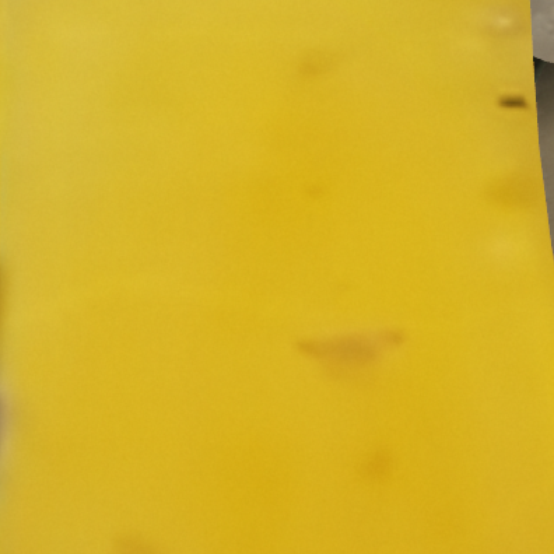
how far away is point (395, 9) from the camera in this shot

roughly 12.3 cm

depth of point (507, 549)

roughly 10.5 cm

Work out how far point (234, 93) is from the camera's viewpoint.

roughly 11.7 cm

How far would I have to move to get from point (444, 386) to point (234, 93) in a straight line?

roughly 4.4 cm

